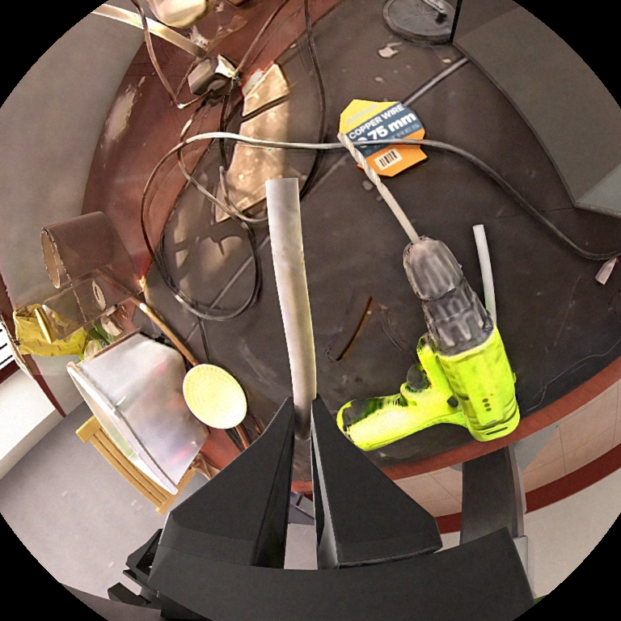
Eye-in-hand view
Q1. how far away is the cord at (x=220, y=134) from the camera in this shot
I need it in centimetres.
A1. 14.3

Q2. How far does the camera sit from the curved translucent sheet at (x=90, y=253) in centimetres?
A2. 23.8

Q3. Order the whitish tube at (x=280, y=197) and the white plastic storage bin at (x=132, y=399) by distance to the camera: which is closest?
A3. whitish tube

Q4. In this picture, how far from the camera is the green cordless drill at (x=474, y=363) in centimetres?
A4. 13.5

Q5. From this vantage point, how far off is pixel (x=193, y=200) in centimetres?
A5. 21.5

Q6. Report the depth value at pixel (x=397, y=42). I need it in centimetres.
A6. 10.0

Q7. Give me the depth of pixel (x=553, y=291). I need it in centimetres.
A7. 13.6

Q8. If I'm looking through this camera, how far away is pixel (x=574, y=345) in centimetres?
A8. 14.0

